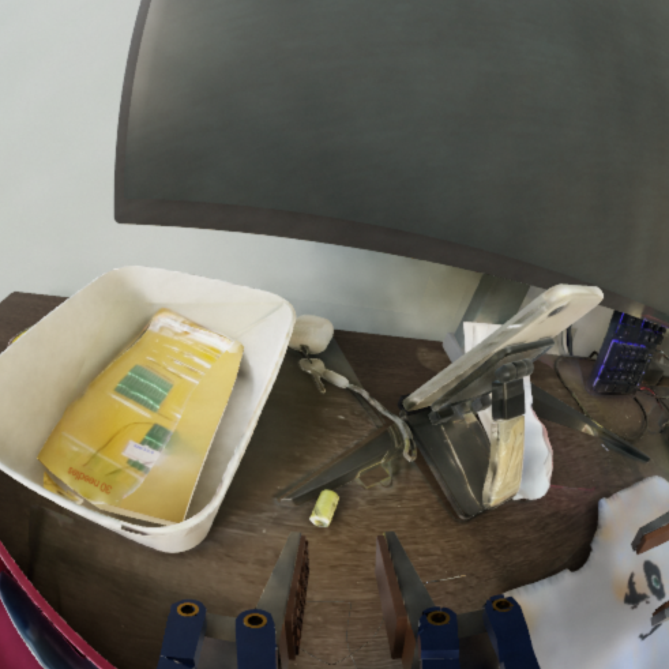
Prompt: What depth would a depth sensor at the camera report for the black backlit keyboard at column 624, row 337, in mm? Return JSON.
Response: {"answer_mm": 342}

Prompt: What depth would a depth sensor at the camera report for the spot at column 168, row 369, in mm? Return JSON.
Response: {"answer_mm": 237}

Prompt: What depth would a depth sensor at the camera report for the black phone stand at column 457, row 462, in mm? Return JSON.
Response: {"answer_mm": 236}

